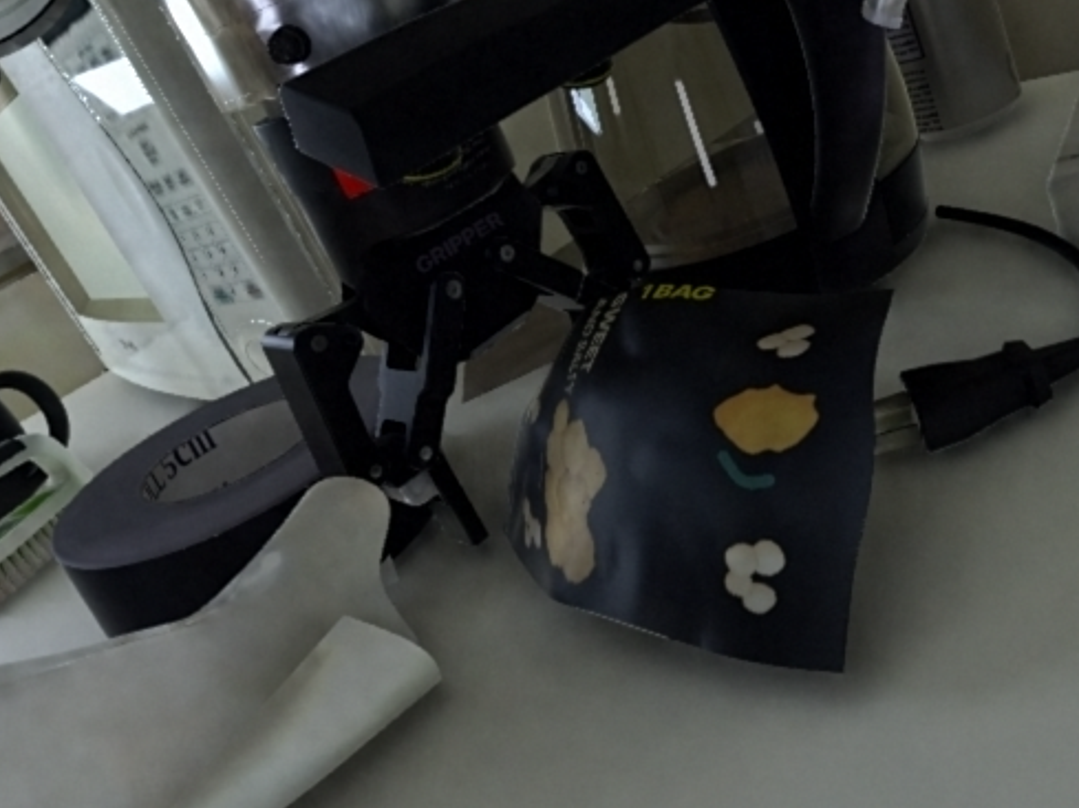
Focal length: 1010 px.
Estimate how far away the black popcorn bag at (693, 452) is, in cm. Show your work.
Actual span ~ 9.8 cm
Edge pixels: (670, 639), (714, 287)
Span in the image = sqrt((714 - 670)**2 + (639 - 287)**2) = 355 px
Depth = focal length * actual span / span in the image = 1010 * 9.8 / 355 = 27.9 cm
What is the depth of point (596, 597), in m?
0.279
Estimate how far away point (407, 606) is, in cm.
35.8
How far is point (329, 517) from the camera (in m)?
0.307
